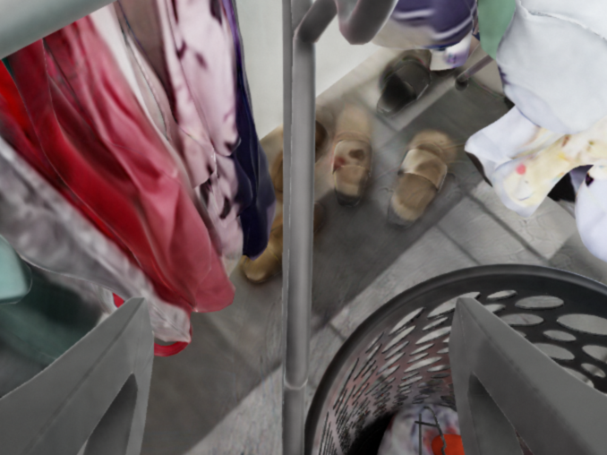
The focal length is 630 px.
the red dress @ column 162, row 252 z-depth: 58.5 centimetres
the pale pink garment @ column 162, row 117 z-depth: 49.9 centimetres
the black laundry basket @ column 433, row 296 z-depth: 65.2 centimetres
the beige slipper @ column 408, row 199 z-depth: 129.2 centimetres
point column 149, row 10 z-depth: 42.1 centimetres
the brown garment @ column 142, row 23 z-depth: 43.0 centimetres
